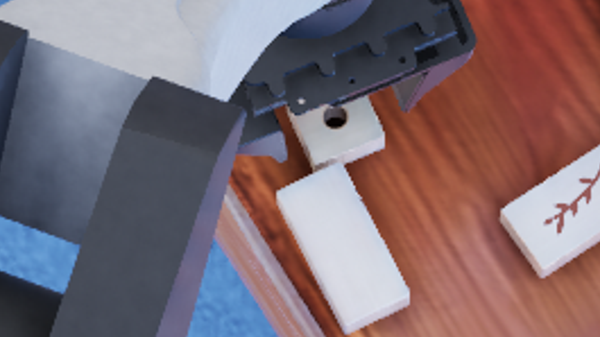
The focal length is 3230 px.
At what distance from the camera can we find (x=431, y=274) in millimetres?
1273

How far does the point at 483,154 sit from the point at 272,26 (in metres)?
0.345

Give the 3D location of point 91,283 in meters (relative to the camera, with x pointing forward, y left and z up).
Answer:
(0.816, 0.053, -0.029)

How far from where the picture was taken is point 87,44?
2.757 ft

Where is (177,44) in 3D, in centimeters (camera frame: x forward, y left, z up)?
(85.1, 3.2, 3.3)

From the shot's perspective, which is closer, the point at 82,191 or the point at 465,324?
the point at 82,191

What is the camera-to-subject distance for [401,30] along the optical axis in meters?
1.183

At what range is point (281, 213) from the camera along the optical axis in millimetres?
1282

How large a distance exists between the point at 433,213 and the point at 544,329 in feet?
0.210

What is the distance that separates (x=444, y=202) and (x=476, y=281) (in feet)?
0.114

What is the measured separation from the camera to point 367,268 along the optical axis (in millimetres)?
1259

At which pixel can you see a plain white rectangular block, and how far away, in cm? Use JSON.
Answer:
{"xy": [333, 202], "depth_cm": 126.7}

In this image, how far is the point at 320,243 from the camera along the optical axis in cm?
126.2

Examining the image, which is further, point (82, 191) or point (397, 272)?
point (397, 272)

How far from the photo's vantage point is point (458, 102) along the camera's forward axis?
1.294 m

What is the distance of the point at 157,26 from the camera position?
0.856m

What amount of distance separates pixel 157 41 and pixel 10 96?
4.1 centimetres
